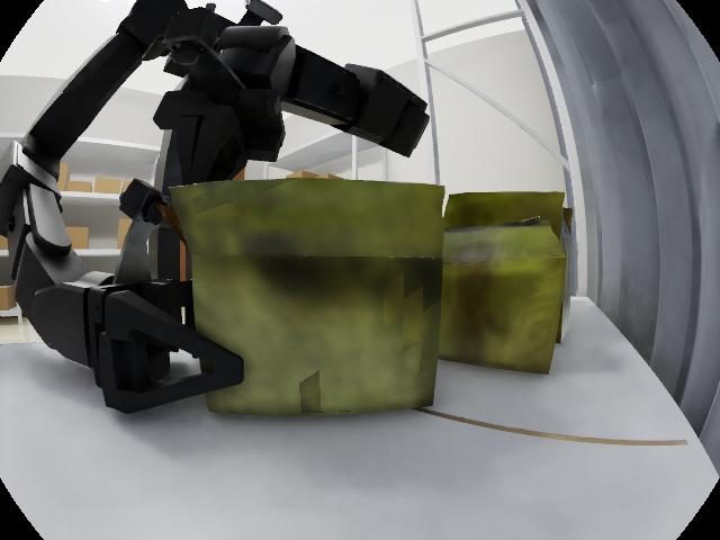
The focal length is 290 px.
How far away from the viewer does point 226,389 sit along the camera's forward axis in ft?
0.439

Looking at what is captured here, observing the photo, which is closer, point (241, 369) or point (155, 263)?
point (241, 369)

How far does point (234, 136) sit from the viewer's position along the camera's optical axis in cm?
18.4

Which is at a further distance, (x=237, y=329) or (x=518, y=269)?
(x=518, y=269)

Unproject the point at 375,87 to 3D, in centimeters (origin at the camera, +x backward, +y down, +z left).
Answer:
(-33.0, -24.5, -2.0)

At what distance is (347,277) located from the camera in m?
0.140

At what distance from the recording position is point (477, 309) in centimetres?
21.6

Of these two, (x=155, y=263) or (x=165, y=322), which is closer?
(x=165, y=322)

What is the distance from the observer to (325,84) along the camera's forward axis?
299mm

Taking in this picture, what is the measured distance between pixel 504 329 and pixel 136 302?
24.5 cm

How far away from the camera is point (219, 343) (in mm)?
132

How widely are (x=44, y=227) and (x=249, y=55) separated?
0.776 feet

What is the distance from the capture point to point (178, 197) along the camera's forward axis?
11.5 centimetres

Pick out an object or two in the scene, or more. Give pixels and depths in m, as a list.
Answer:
- olive-green cardboard box (304, 297): 0.138 m

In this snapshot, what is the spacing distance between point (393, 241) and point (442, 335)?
13.1 centimetres

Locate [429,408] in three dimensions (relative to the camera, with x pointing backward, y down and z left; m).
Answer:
(-0.151, 0.081, -0.040)

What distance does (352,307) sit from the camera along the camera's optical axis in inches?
5.51

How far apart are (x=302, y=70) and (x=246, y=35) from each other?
96mm
